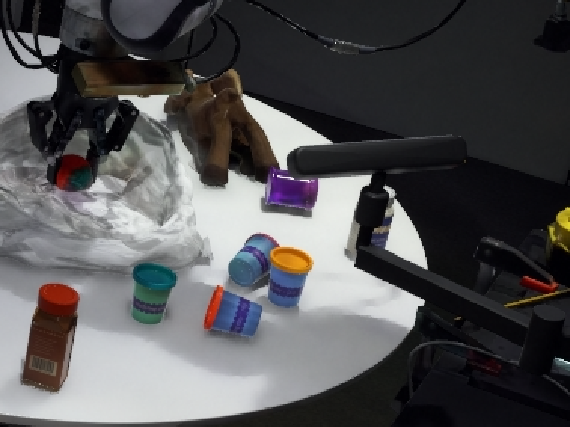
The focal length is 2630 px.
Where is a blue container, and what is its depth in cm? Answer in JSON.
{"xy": [254, 264], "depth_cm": 305.1}
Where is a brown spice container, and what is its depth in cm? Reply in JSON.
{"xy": [36, 368], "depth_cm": 277.3}
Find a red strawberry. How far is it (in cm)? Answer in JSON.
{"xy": [70, 178], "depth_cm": 314.4}
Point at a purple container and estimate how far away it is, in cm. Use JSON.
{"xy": [279, 184], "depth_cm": 324.7}
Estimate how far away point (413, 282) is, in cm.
254.4
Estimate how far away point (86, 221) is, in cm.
313.5
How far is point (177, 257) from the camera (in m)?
3.065
